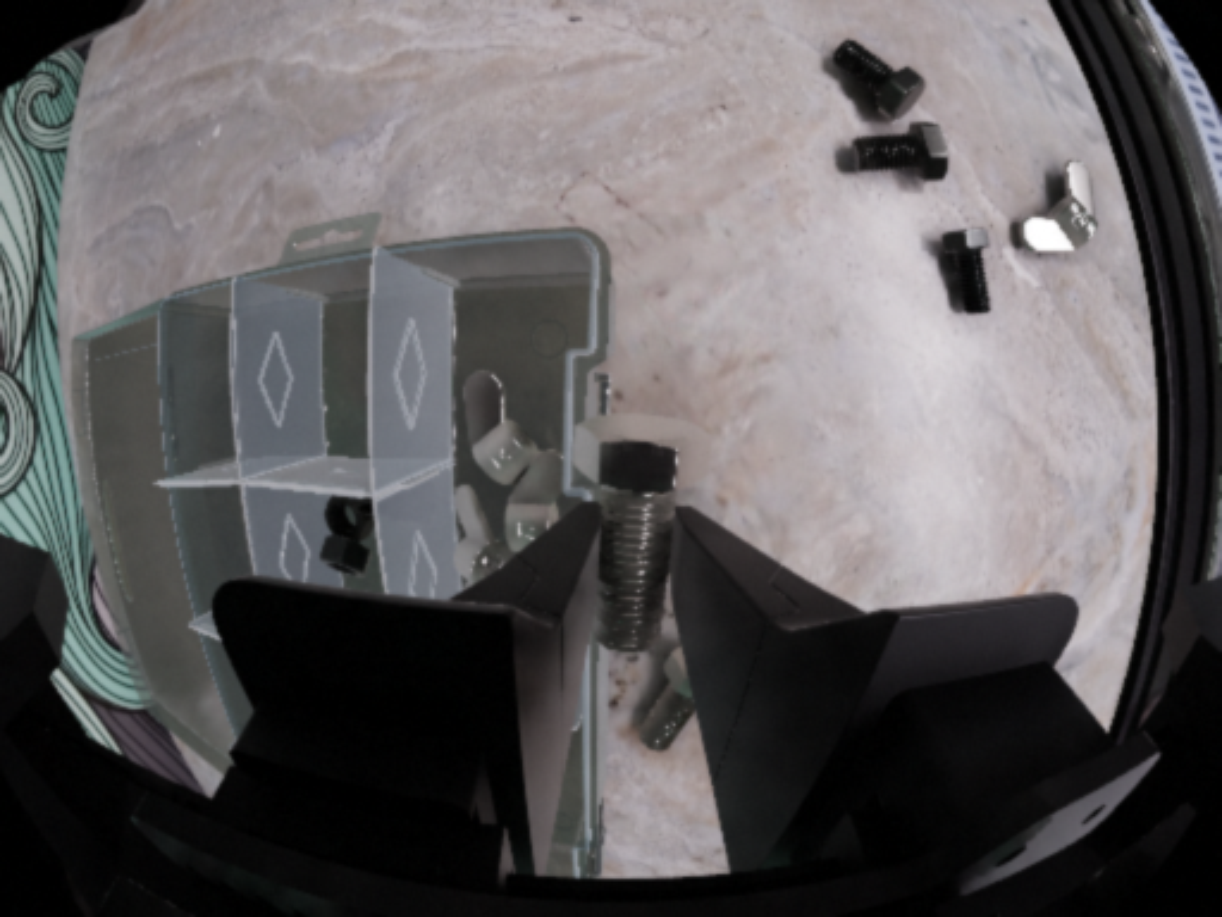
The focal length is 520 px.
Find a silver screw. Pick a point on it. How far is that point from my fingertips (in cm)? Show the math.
Where the fingertips would meet: at (627, 526), depth ≈ 11.1 cm
Silver screw: at (626, 598), depth ≈ 10.2 cm
Ahead = object depth - fingertip depth = 10.2 - 11.1 = -0.9 cm
Right of the fingertips ≈ 0.0 cm
Down from the fingertips ≈ 1.3 cm
Straight-line distance = sqrt(ahead^2 + right^2 + down^2) = sqrt((-0.9)^2 + 0.0^2 + 1.3^2) = 1.6 cm
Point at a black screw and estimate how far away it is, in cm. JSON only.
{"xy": [896, 91], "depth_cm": 13.2}
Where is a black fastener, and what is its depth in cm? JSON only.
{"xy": [347, 559], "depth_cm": 19.1}
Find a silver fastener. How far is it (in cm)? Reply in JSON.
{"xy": [1072, 218], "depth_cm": 13.0}
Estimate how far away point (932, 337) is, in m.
0.165
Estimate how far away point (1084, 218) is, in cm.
12.7
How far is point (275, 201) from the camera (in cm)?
19.4
